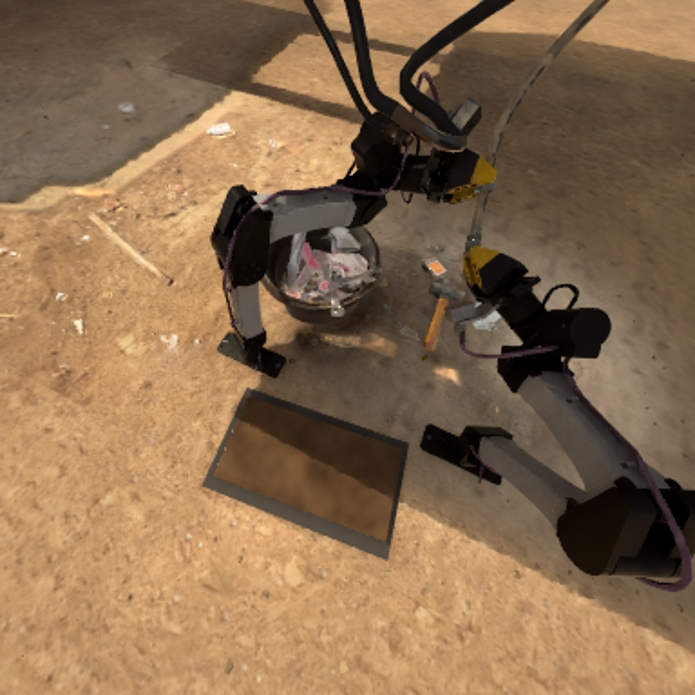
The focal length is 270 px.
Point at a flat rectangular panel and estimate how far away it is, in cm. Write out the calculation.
Location: (308, 518)
Endpoints: (226, 433), (398, 502)
Size in the image = √((398 − 226)² + (502 − 433)²) = 185 px
Real size ≈ 45.7 cm
Depth = focal length × real size ÷ size in the image = 270 × 45.7 ÷ 185 = 66.7 cm
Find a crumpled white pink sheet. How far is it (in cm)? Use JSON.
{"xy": [353, 263], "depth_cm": 85.5}
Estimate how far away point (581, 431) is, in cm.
36.1
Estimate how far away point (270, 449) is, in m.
0.670
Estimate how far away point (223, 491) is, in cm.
65.0
